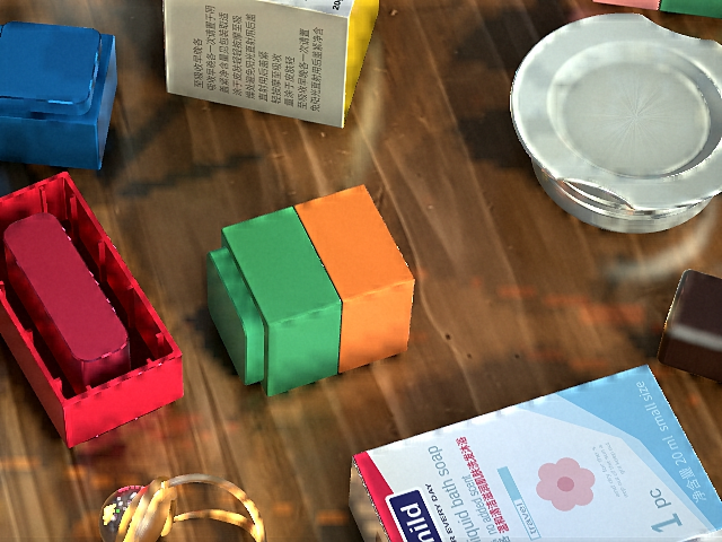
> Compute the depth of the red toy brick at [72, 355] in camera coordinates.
Maybe 55.2 centimetres.
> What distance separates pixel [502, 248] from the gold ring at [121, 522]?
About 13.3 centimetres.
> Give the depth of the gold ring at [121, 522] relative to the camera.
53.3 centimetres, roughly.
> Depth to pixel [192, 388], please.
57.5 centimetres, roughly.
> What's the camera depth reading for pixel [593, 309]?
59.4 centimetres.
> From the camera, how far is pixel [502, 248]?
I'd estimate 60.4 centimetres.
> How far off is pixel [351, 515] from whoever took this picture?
Depth: 55.6 centimetres.
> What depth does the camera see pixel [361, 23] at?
Approximately 61.7 centimetres.
